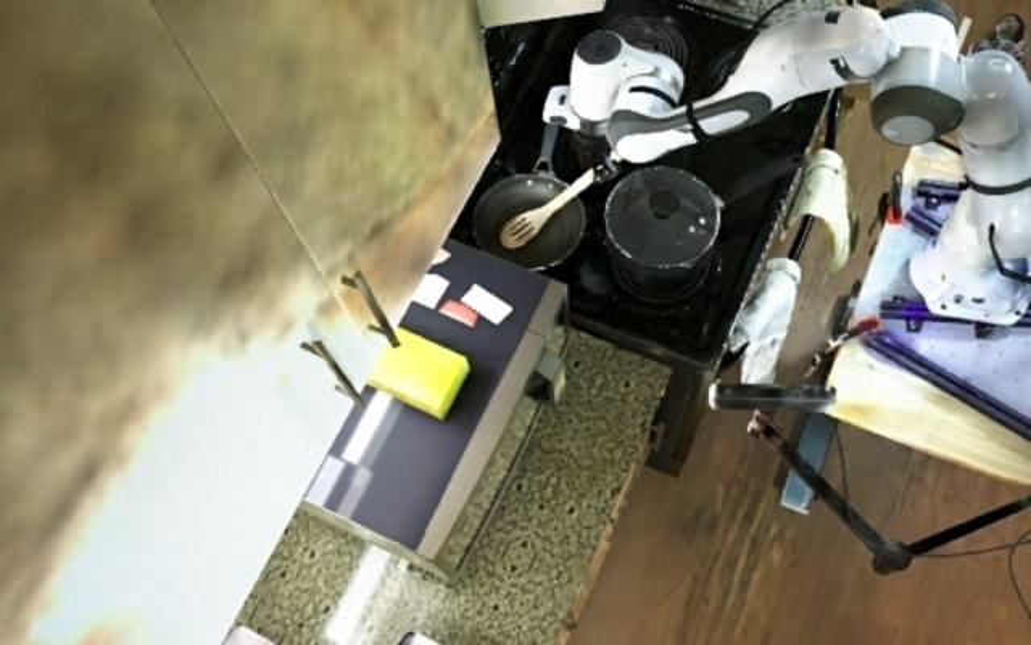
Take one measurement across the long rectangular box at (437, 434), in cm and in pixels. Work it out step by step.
Actual size ≈ 49.7 cm
Edges: (376, 546), (529, 269)
Apparent size = sqrt((529 - 376)^2 + (546 - 269)^2) = 316 px
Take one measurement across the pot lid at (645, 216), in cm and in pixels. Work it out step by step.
Actual size ≈ 20.3 cm
Edges: (604, 216), (718, 216)
Apparent size = 718 - 604 = 114 px
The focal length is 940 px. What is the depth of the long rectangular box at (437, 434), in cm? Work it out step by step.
Depth = focal length * actual size / apparent size = 940 * 49.7 / 316 = 147.8 cm
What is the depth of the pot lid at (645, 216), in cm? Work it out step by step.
Depth = focal length * actual size / apparent size = 940 * 20.3 / 114 = 167.4 cm
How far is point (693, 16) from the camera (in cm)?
200.1
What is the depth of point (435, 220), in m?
1.179
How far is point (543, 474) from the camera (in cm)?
170.1
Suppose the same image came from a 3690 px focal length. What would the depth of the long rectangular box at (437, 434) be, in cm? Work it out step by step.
Depth = focal length * actual size / apparent size = 3690 * 49.7 / 316 = 580.4 cm
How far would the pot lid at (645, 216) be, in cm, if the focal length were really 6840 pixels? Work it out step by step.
Depth = focal length * actual size / apparent size = 6840 * 20.3 / 114 = 1218.0 cm
